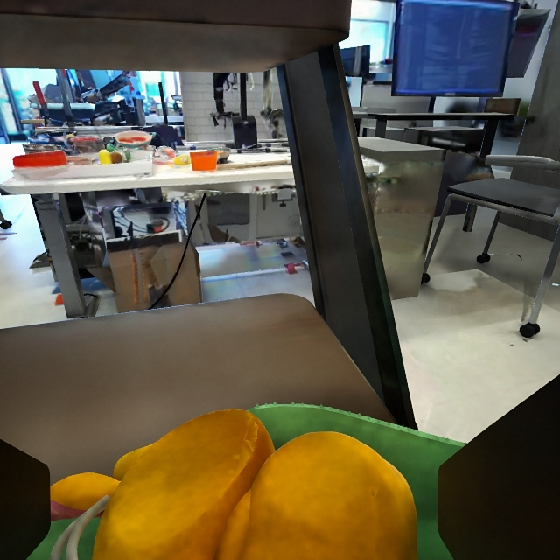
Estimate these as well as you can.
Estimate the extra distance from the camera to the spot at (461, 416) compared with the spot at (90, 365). 89.8 centimeters
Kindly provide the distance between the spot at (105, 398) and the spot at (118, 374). 1.3 centimeters
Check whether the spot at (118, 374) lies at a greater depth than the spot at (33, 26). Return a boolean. true
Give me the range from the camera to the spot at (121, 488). 6.2 centimeters
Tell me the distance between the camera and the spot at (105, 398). 13.2 centimeters
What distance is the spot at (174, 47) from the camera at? 13.9 centimeters
